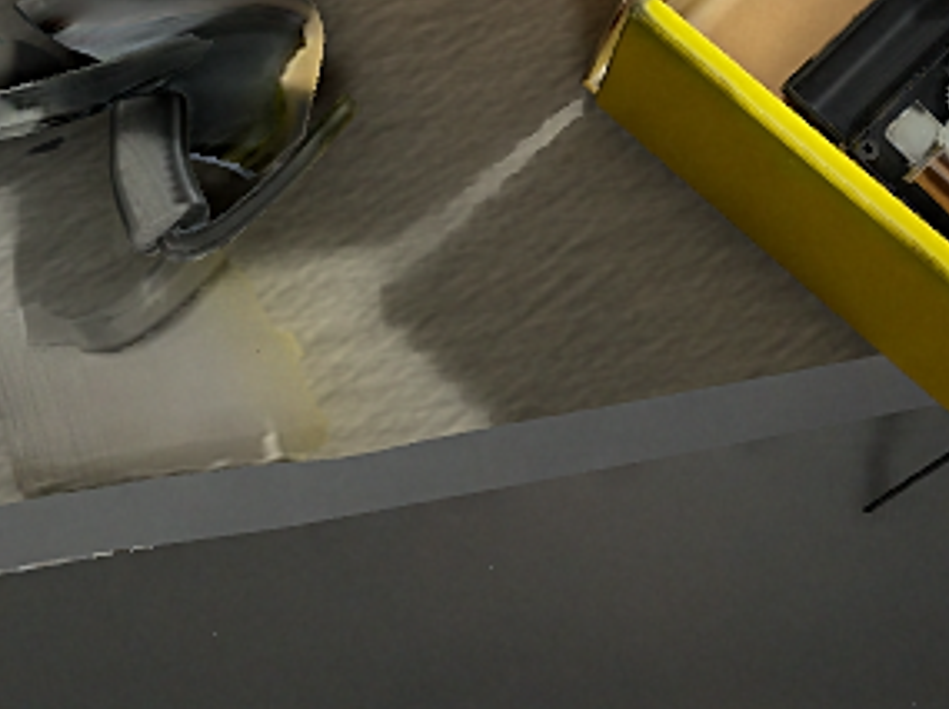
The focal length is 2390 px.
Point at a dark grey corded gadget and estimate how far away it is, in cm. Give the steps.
Location: (211, 124)
Edges: (110, 115), (318, 13)
Span in pixels = sqrt((318 - 110)^2 + (115 - 13)^2) = 232 px
Actual span ≈ 5.1 cm
Distance from the camera = focal length * actual span / span in pixels = 2390 * 5.1 / 232 = 52.5 cm
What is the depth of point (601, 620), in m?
1.025
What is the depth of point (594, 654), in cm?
102.0
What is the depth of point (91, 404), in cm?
49.9
